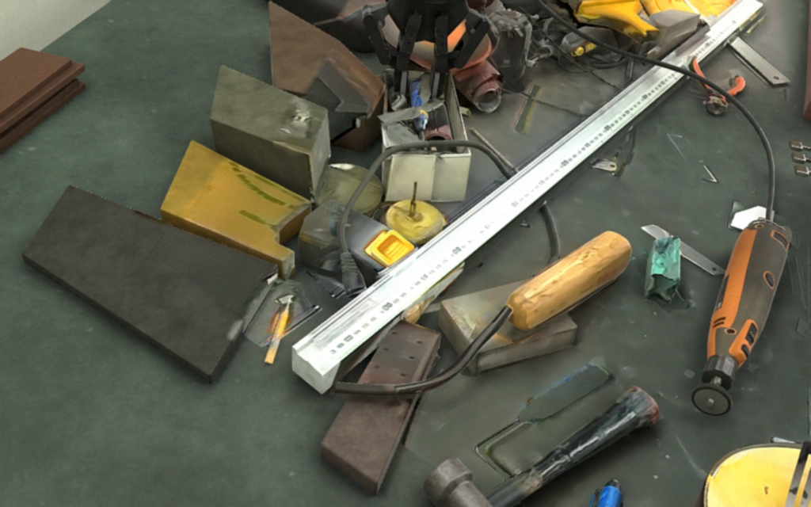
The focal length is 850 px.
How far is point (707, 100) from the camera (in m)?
1.039
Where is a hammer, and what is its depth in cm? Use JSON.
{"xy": [627, 413], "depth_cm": 63.6}
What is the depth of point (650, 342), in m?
0.728
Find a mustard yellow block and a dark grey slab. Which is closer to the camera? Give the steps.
Mustard yellow block: at (191, 203), depth ≈ 78.3 cm
Dark grey slab: at (212, 302), depth ≈ 70.3 cm
Compare the depths: 70.3 < 78.3
Closer to the camera: dark grey slab
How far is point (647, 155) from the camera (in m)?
0.952
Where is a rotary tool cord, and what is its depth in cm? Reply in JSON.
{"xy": [770, 213], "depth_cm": 84.2}
